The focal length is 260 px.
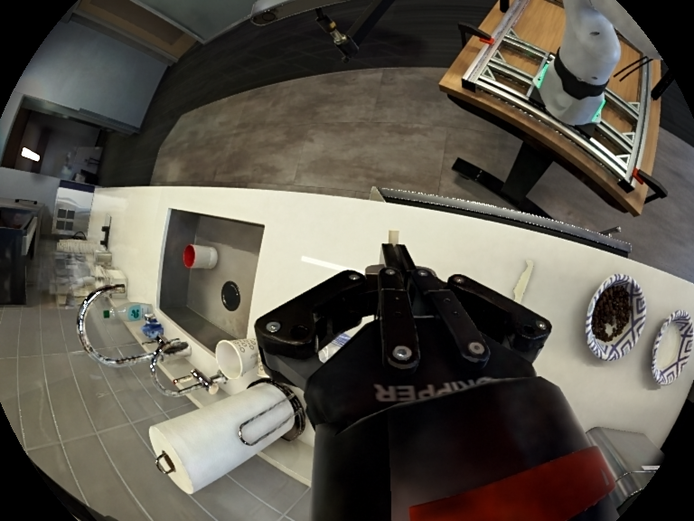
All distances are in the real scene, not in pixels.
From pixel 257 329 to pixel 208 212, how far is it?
29.44 inches

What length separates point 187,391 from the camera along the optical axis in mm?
520

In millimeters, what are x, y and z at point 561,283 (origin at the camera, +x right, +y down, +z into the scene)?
(371, 40, 337)

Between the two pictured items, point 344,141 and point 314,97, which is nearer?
point 344,141

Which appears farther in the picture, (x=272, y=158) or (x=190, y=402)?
(x=272, y=158)

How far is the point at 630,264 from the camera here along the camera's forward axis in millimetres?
270

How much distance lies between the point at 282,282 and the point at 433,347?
0.514 metres

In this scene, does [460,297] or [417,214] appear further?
[417,214]

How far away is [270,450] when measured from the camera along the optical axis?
1.543 ft

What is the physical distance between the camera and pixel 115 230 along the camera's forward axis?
1.173 m

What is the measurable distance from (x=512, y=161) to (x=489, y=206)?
0.961 metres

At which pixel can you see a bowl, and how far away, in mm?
(608, 349), 267 mm

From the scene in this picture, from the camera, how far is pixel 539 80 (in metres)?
0.376

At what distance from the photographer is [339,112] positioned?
1.514 m

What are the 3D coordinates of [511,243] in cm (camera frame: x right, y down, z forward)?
(28.1, -2.9, 38.0)

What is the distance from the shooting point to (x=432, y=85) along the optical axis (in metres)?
1.263

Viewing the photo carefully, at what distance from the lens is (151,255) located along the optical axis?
2.865 ft

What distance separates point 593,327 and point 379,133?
4.661 ft

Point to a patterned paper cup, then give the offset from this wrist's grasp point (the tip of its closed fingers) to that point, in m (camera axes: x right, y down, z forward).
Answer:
[241, 355], offset (-0.245, 0.197, 0.301)
